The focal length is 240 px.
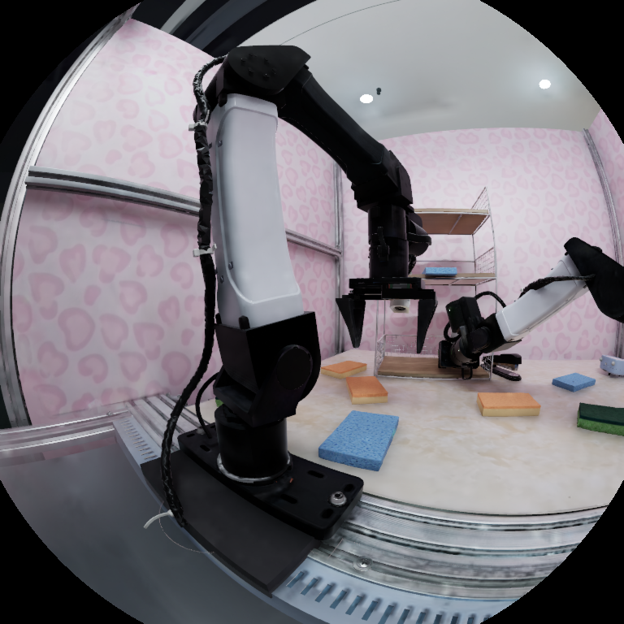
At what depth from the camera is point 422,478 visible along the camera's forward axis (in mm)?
198

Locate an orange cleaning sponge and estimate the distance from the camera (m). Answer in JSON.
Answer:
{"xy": [517, 405], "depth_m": 0.279}

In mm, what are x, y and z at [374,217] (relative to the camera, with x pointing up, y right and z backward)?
(130, 87, -311)

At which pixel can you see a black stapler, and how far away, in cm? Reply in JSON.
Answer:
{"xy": [504, 359], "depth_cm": 47.4}

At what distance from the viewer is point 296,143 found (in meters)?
0.763

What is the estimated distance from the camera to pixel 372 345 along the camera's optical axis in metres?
0.941

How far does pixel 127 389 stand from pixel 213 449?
275mm

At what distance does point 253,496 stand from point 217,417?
0.074m

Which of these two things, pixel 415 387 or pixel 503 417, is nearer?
pixel 503 417

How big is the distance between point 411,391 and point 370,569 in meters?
0.405

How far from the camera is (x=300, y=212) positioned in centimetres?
79.6

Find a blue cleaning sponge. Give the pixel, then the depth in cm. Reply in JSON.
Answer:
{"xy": [362, 439], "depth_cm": 26.6}

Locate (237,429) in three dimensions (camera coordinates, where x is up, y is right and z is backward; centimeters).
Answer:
(-8.9, -5.7, -16.5)

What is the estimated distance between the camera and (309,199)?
84.1 centimetres

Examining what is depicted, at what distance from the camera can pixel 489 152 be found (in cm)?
64.2

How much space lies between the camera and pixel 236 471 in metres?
0.168

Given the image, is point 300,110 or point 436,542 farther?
point 300,110

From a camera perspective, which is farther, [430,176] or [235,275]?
[430,176]

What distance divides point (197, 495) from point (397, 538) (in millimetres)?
172

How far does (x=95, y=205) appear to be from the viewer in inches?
11.00
